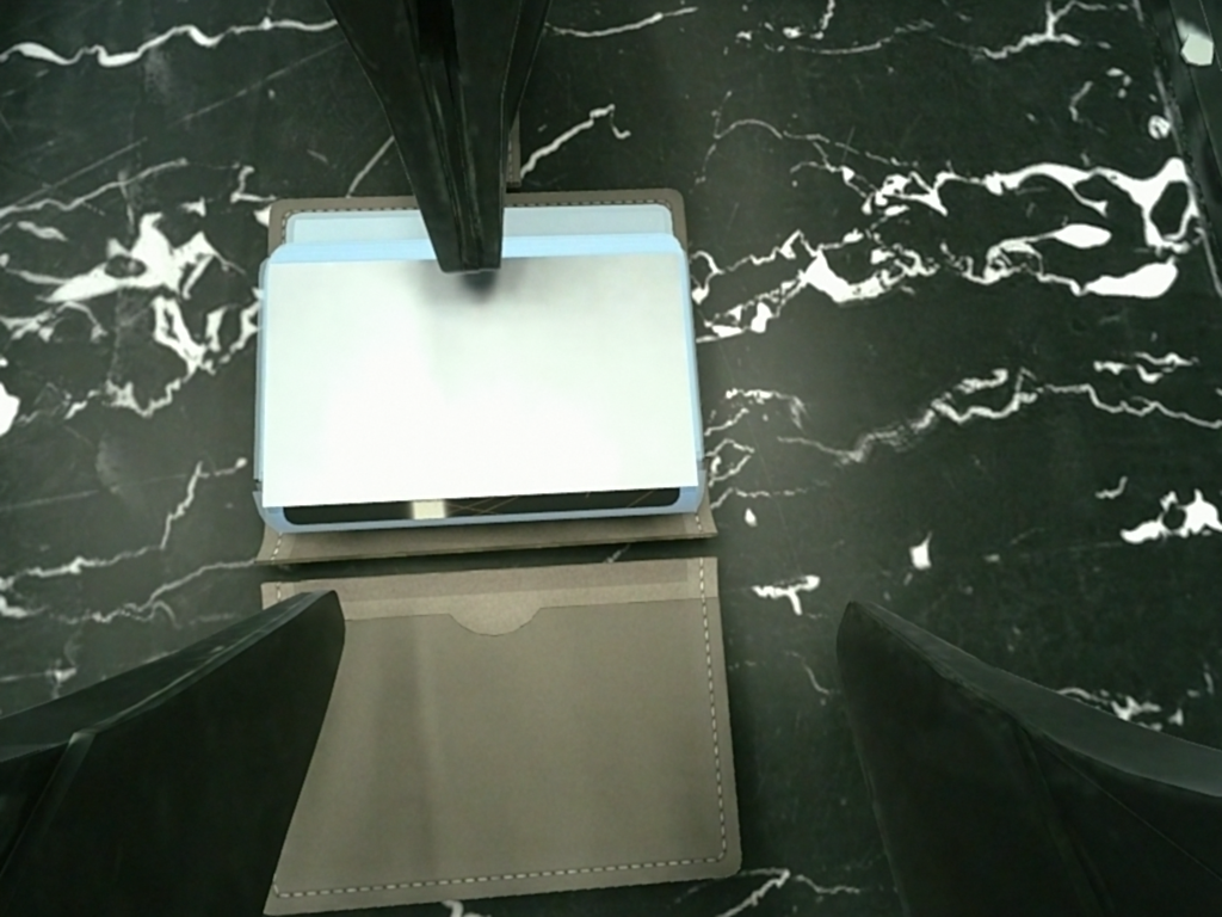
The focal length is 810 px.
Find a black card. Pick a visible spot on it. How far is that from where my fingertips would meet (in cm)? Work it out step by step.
Where the fingertips would meet: at (585, 587), depth ≈ 14.2 cm
Black card: at (407, 508), depth ≈ 17.5 cm
Ahead = object depth - fingertip depth = 17.5 - 14.2 = 3.3 cm
Right of the fingertips ≈ -3.9 cm
Down from the fingertips ≈ -1.2 cm
Total distance = √(ahead² + right² + down²) = √(3.3² + (-3.9)² + (-1.2)²) = 5.2 cm
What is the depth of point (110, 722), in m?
0.085
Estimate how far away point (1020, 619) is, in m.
0.199
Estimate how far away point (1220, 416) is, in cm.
21.3
